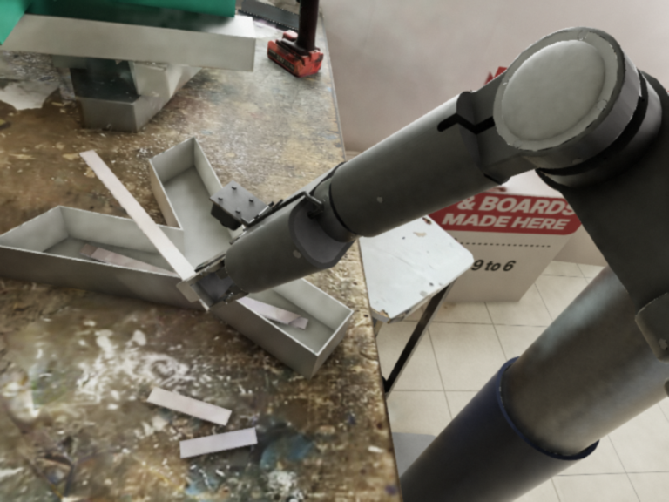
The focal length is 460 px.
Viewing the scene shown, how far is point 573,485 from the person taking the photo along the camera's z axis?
150.2 cm

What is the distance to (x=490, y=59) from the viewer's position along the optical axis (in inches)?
55.17

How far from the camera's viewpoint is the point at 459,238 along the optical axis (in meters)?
1.628

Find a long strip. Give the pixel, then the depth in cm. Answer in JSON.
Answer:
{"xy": [131, 209], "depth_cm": 49.5}

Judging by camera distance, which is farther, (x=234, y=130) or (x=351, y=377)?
(x=234, y=130)

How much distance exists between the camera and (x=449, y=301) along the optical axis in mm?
1931

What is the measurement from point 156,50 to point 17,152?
23.6 centimetres

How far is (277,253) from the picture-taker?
28.0 centimetres

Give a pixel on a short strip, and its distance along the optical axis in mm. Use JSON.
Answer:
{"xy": [226, 438], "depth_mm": 433}

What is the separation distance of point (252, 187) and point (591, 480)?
1537 millimetres

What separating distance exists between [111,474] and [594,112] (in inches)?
17.28

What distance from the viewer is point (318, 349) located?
51.7 centimetres

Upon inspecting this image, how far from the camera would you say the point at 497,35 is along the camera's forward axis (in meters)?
1.347

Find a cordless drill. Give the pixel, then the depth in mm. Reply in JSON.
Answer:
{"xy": [304, 57], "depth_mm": 907}

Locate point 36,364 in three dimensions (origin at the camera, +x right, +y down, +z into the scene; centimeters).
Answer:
(-28.8, 11.0, 44.8)

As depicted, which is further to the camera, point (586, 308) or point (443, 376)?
point (443, 376)

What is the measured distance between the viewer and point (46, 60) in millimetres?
801

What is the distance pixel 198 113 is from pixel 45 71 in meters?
0.262

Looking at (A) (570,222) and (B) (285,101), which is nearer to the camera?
(B) (285,101)

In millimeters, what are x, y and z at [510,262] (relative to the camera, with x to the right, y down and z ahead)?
(674, 45, 1782)
